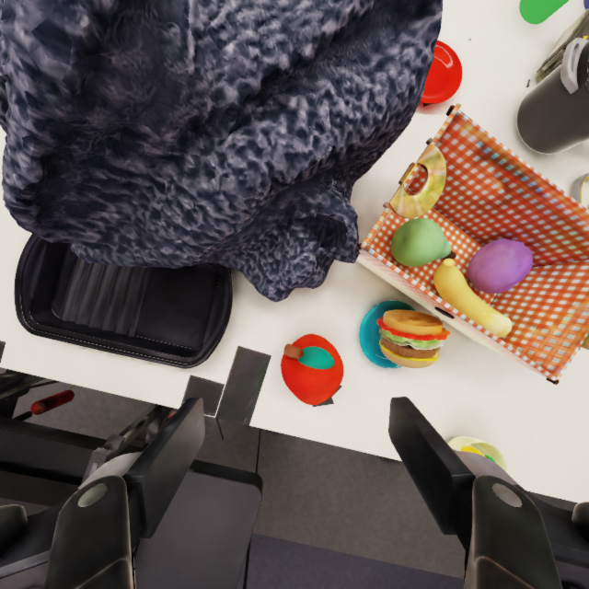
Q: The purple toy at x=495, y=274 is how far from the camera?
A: approx. 26.9 centimeters
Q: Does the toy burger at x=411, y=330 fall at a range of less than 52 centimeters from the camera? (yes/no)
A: yes
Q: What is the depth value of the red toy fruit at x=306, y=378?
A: approx. 23.1 centimeters
